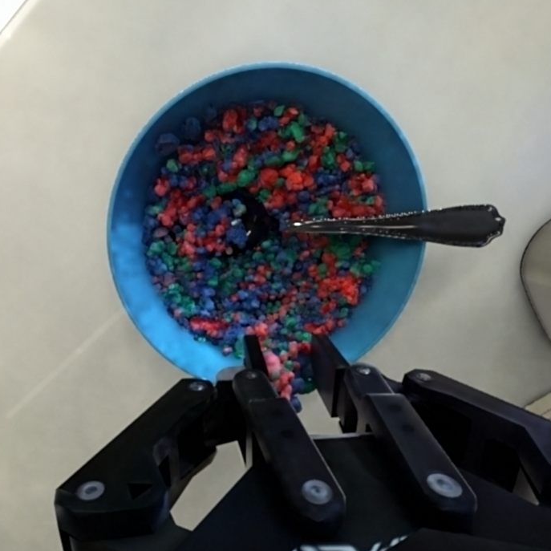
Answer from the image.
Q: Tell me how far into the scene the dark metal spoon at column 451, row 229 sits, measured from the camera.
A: 21.7 centimeters
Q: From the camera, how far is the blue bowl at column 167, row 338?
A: 22.2 centimeters
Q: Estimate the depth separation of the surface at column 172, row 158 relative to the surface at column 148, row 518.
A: 15.2 centimeters
